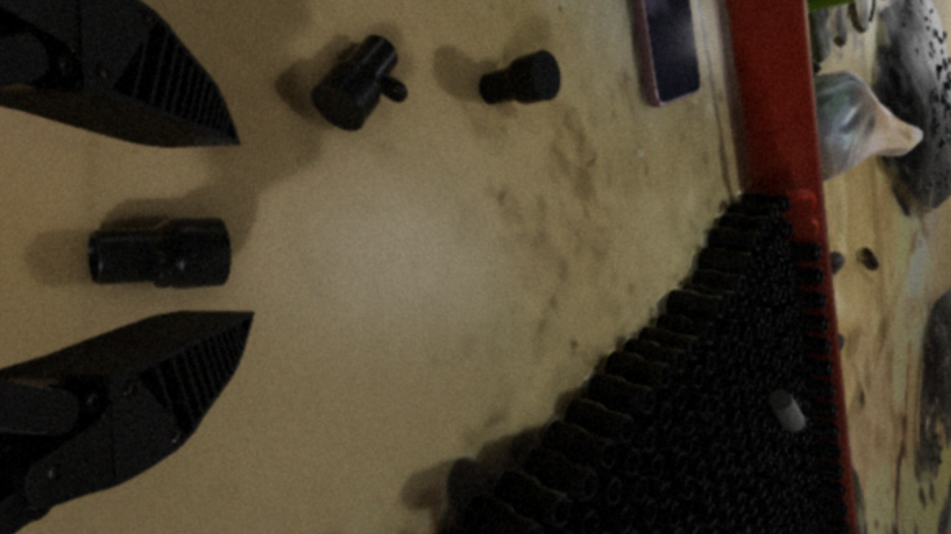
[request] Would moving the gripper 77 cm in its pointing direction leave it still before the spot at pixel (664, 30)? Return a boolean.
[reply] false
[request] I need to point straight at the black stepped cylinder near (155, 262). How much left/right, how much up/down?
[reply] 2.9 cm to the left and 1.1 cm down.
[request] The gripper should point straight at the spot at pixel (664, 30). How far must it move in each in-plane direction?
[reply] Translate 19.7 cm to the right and 15.2 cm up.
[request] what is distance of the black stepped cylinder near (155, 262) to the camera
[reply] It's 20.0 cm away.
